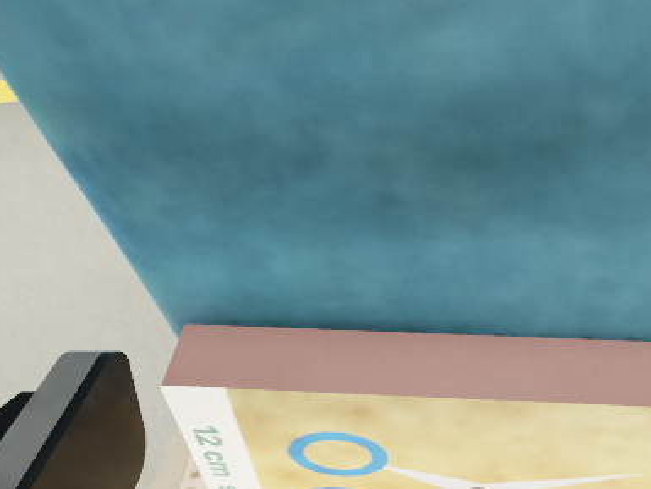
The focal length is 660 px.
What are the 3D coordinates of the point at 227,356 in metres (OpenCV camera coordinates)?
(-0.024, 0.027, 0.168)

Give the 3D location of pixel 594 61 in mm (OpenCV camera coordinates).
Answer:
(47, -32, 109)

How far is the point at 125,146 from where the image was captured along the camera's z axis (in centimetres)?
13.8

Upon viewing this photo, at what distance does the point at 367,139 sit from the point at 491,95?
2.6 centimetres

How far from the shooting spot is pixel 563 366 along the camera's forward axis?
155 mm

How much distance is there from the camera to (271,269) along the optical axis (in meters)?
0.16

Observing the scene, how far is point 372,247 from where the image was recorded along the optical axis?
0.487 feet

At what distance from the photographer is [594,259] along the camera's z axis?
14.1cm

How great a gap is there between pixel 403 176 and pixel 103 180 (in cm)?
6.4

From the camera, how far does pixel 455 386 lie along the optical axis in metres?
0.15

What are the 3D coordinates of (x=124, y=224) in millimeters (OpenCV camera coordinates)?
(-45, -5, 155)

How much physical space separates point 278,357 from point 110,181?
2.25 inches

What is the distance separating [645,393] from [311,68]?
105 mm

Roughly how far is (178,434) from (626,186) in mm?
791

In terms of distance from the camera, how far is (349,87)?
120 mm

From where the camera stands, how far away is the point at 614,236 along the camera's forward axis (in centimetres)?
13.6

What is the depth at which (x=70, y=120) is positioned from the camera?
13.6cm
